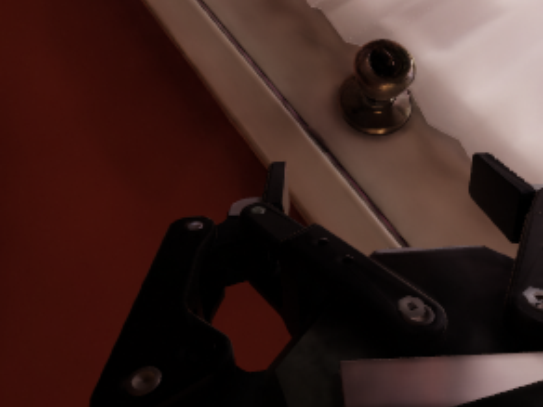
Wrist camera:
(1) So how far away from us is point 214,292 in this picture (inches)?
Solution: about 4.8 in
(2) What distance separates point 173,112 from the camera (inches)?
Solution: about 12.6 in
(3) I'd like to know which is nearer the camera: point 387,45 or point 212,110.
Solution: point 387,45
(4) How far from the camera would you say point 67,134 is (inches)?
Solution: about 12.8 in
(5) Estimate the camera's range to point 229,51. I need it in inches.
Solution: about 12.1 in
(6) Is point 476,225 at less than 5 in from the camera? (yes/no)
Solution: no
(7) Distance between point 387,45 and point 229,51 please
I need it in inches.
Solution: about 5.5 in
